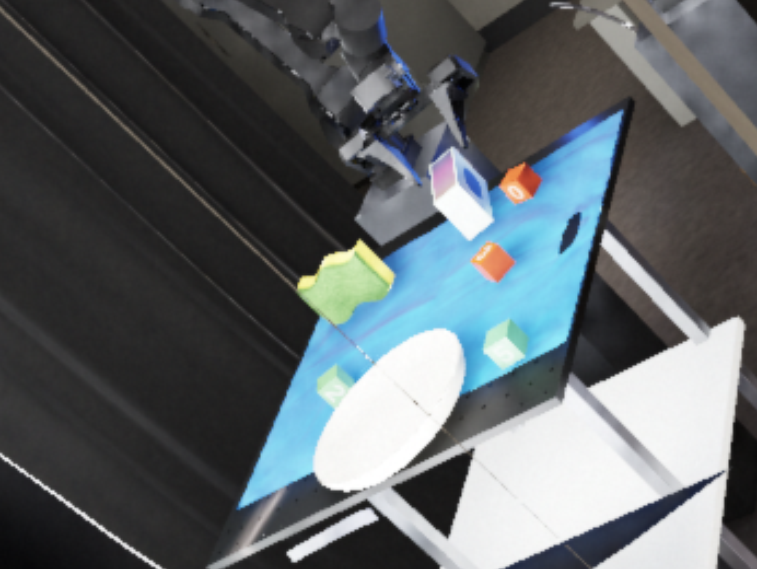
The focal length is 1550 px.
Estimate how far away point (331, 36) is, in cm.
188.4
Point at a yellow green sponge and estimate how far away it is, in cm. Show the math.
Position in the image: (351, 270)
Edge pixels: (324, 259), (362, 301)
Size in the image = √((362 − 324)² + (301 − 259)²) = 57 px
Actual size ≈ 6.9 cm
Depth = focal length × actual size / size in the image = 1550 × 6.9 / 57 = 187.6 cm
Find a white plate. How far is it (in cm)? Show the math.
Position in the image: (348, 447)
Edge pixels: (321, 483), (461, 343)
Size in the image = √((461 − 321)² + (483 − 343)²) = 198 px
Actual size ≈ 20.2 cm
Depth = focal length × actual size / size in the image = 1550 × 20.2 / 198 = 158.1 cm
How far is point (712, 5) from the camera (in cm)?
184.0
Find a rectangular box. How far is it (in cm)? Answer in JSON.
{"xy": [451, 171], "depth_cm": 181.7}
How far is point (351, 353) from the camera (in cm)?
180.6
